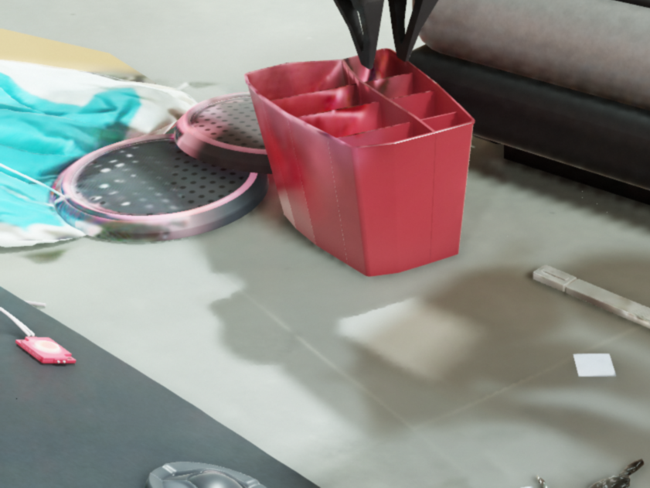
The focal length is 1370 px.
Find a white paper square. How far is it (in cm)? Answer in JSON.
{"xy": [583, 366], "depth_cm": 104.1}
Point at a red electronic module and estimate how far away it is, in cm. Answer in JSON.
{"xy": [45, 352], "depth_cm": 100.6}
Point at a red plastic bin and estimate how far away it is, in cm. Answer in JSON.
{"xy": [353, 156], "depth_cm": 110.9}
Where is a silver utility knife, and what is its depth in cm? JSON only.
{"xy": [550, 278], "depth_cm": 114.9}
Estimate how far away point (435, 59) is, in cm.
131.1
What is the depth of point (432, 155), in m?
1.135
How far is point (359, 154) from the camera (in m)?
1.107
